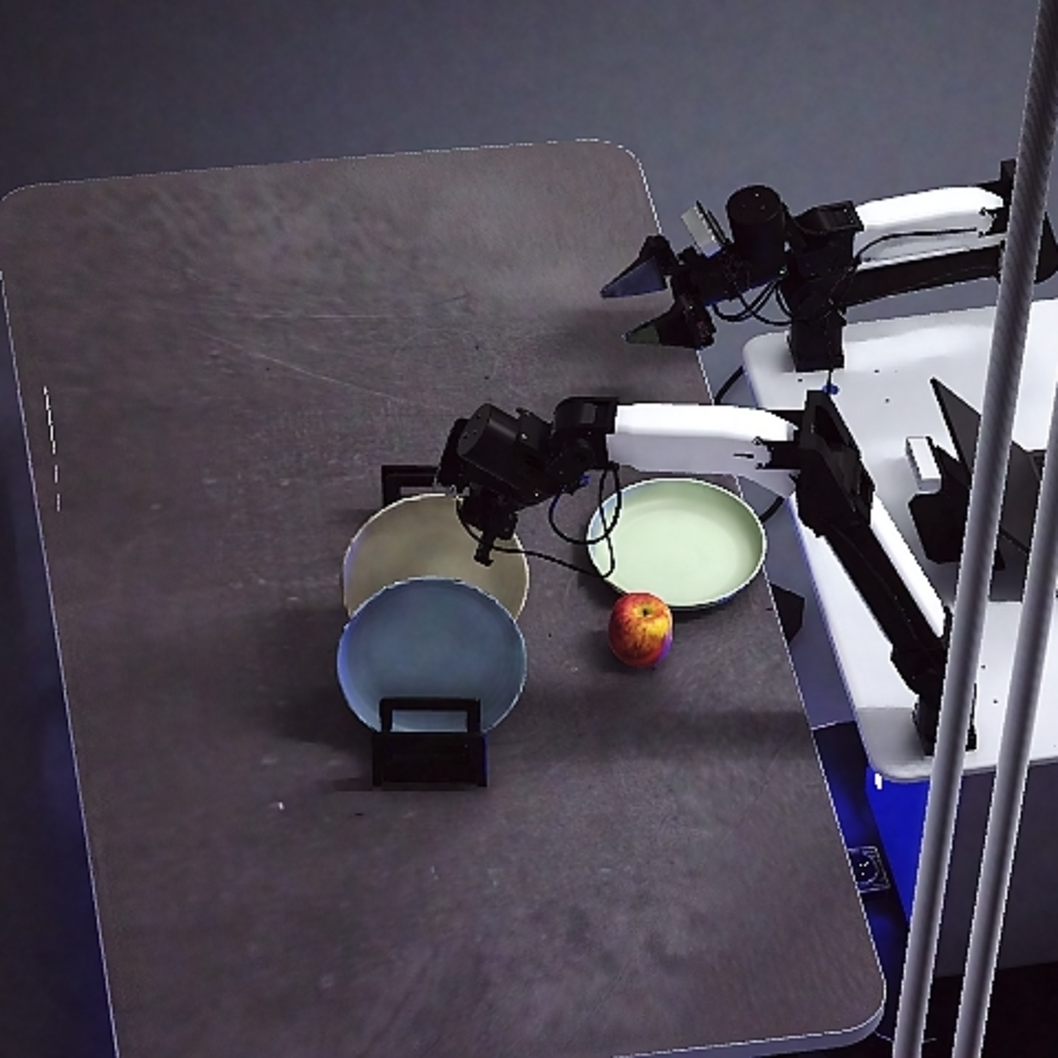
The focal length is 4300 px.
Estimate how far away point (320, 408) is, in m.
4.84
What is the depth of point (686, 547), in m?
4.71
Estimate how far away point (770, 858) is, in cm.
441.0
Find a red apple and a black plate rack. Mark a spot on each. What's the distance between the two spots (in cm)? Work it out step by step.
Red apple: pixel (638, 616), depth ≈ 455.6 cm
Black plate rack: pixel (450, 763), depth ≈ 442.8 cm
Offset in the image plane ≈ 24.3 cm
Depth offset = 455.6 - 442.8 = 12.8 cm
Total distance = √(offset in the image plane² + depth offset²) = √(24.3² + 12.8²) = 27.5 cm
